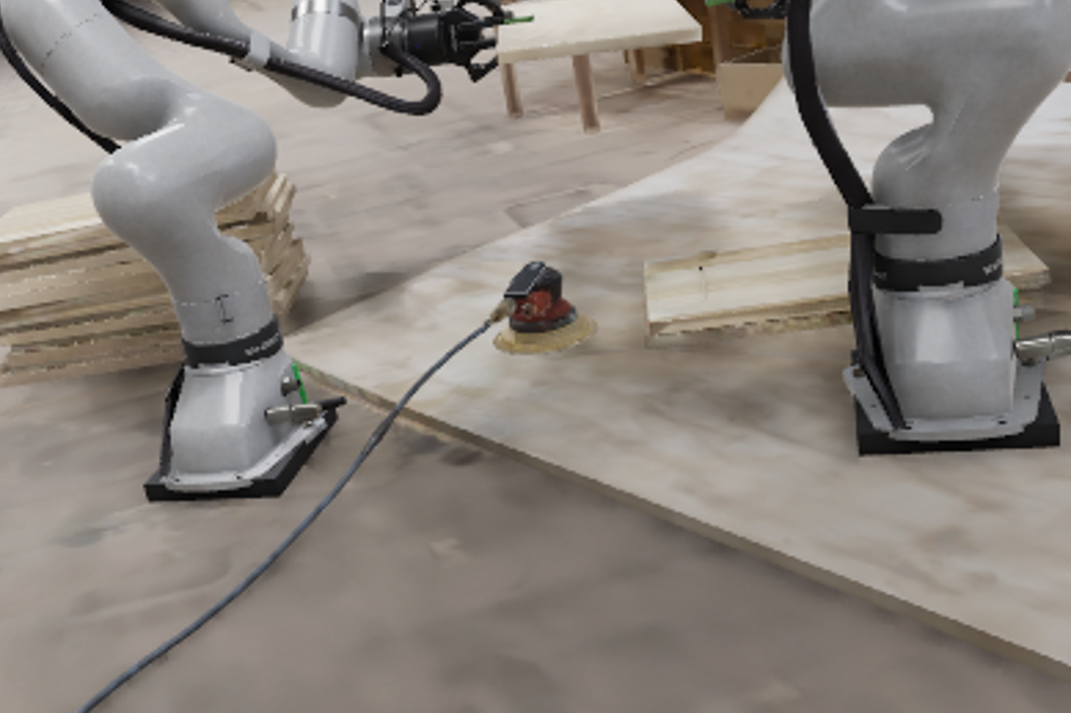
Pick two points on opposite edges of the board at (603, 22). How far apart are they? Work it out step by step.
Physical size: about 24.4 cm
Edges: (498, 35), (687, 13)
Size in the image = sqrt((687 - 498)^2 + (35 - 13)^2) = 190 px
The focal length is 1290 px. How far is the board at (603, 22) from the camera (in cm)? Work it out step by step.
Distance from the camera = focal length * physical size / size in the image = 1290 * 24.4 / 190 = 165.7 cm
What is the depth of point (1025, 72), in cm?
110.7
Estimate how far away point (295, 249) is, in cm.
206.9
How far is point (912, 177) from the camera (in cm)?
119.4
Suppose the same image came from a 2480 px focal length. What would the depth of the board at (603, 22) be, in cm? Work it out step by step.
Distance from the camera = focal length * physical size / size in the image = 2480 * 24.4 / 190 = 318.5 cm
